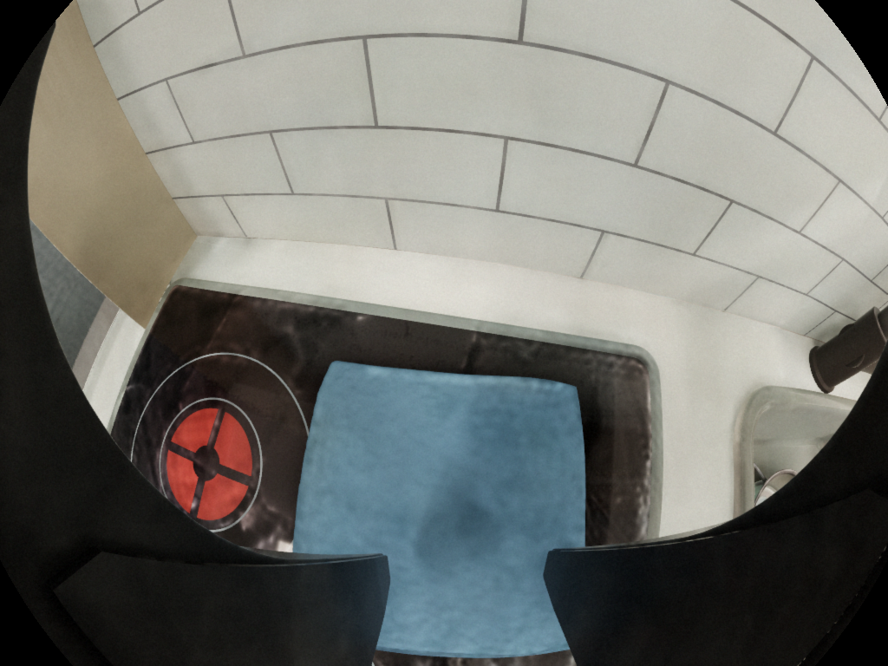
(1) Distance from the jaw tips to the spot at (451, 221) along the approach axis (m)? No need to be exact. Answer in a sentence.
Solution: Along the gripper's pointing direction, the spot at (451, 221) lies ahead of the fingertips by 0.08 m.
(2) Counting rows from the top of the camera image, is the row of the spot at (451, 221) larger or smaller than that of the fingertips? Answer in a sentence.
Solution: The row number is smaller for the spot at (451, 221).
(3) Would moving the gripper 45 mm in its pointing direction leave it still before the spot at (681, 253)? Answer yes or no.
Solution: yes
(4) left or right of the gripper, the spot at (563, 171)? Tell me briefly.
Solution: Measured against the claw, the spot at (563, 171) lies right.
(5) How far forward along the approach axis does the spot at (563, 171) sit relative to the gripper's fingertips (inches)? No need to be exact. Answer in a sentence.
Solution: Only counting the approach direction, the spot at (563, 171) is forward of the fingertip plane by 2 in.
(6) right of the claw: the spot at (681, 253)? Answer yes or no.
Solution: yes
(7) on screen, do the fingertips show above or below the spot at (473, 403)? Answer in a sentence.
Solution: In the frame, the fingertips are below the spot at (473, 403).
